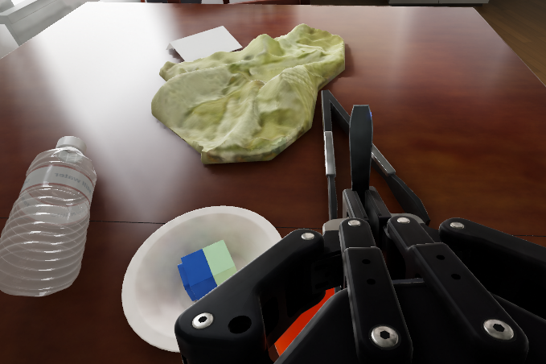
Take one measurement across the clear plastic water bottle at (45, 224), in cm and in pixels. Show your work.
Physical span ≈ 15.3 cm
Edge pixels: (32, 296), (59, 148)
Apparent span = sqrt((59 - 32)^2 + (296 - 148)^2) = 150 px
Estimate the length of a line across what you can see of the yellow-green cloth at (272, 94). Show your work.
Physical span ≈ 28.5 cm
Edge pixels: (165, 125), (334, 77)
Apparent span = sqrt((334 - 165)^2 + (125 - 77)^2) = 176 px
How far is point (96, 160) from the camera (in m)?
0.429
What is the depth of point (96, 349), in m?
0.264
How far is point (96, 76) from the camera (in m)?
0.593
